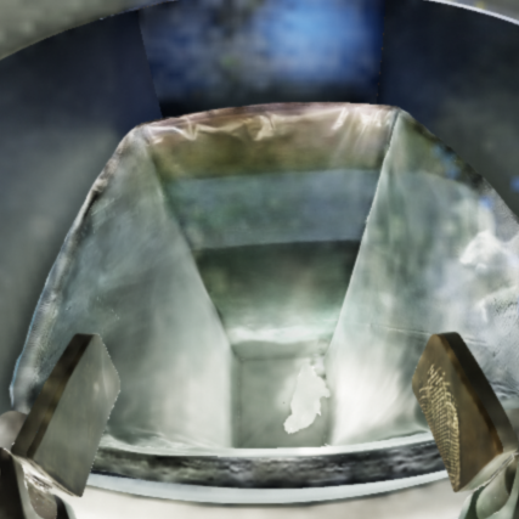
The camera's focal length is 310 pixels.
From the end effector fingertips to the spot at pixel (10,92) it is twenty-seven centimetres.
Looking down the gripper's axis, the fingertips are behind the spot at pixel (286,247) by forty-one centimetres.
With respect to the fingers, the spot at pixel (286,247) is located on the right.
